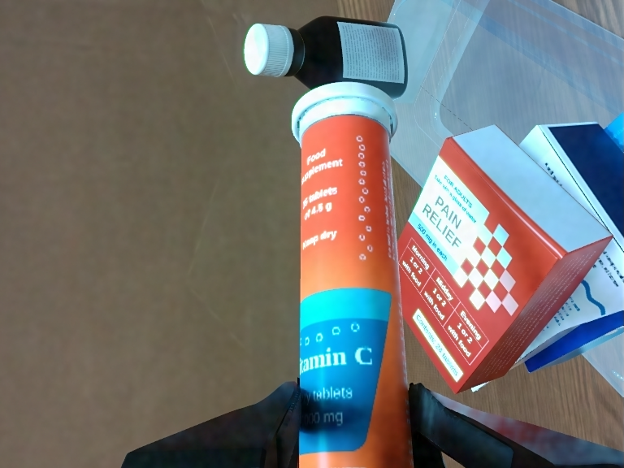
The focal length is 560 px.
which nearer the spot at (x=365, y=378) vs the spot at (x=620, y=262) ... The spot at (x=365, y=378)
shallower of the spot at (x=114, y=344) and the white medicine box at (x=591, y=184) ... The white medicine box at (x=591, y=184)
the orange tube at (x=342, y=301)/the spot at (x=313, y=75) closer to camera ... The orange tube at (x=342, y=301)
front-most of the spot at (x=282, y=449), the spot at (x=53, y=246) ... The spot at (x=282, y=449)
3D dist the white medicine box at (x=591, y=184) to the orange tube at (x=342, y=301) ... 0.13 m
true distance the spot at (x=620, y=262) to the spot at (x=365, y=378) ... 0.12 m
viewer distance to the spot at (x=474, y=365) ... 0.23 m
